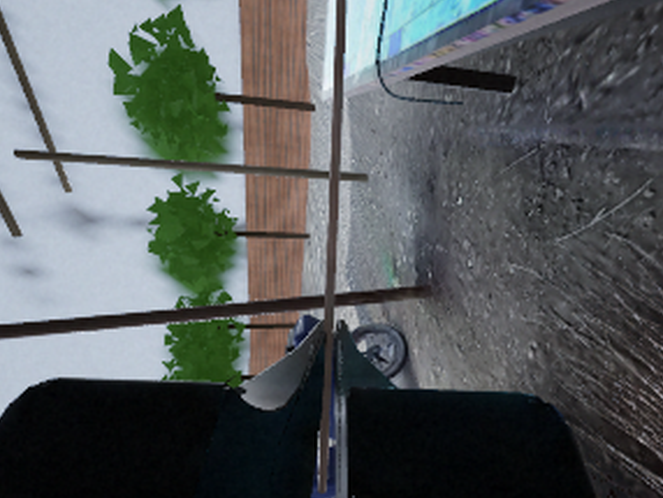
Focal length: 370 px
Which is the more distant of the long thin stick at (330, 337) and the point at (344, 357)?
the long thin stick at (330, 337)
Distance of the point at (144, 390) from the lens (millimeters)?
approx. 34 millimeters
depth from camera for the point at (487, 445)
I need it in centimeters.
approx. 2.8 centimeters
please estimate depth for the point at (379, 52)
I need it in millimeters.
approx. 511 millimeters
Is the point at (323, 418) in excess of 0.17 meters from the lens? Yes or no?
no
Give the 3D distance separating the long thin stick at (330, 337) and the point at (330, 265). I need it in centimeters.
approx. 2.5 centimeters
